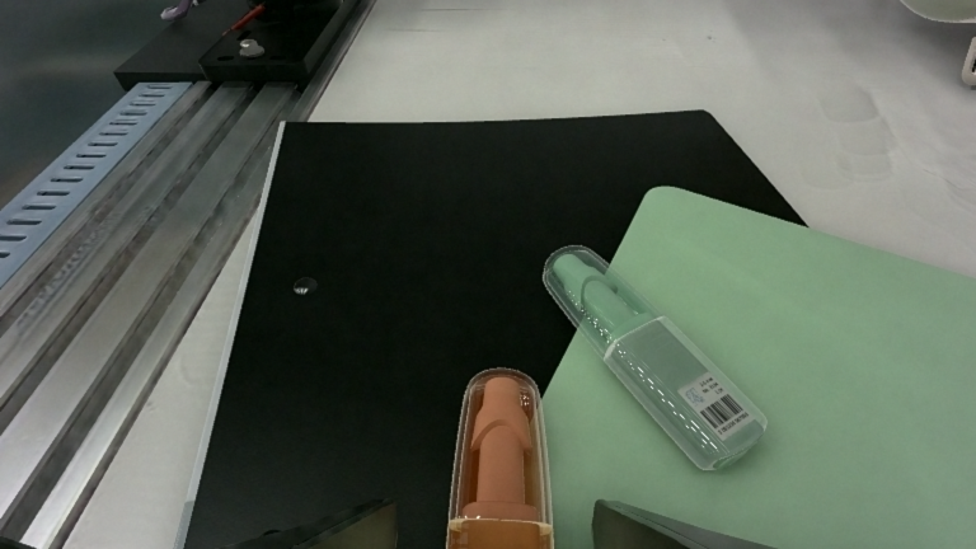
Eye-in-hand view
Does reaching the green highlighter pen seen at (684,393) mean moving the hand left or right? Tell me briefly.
Going by the photo, right.

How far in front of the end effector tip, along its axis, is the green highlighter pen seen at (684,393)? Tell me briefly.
3.3 centimeters.

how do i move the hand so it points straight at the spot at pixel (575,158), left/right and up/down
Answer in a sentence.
The offset is 4.3 centimeters to the right and 4.5 centimeters up.

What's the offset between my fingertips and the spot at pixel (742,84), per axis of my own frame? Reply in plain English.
Should be 16.0 centimeters to the right, 7.7 centimeters up and 25.0 centimeters forward.

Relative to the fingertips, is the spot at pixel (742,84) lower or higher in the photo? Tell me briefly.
The spot at pixel (742,84) is higher in the photo.

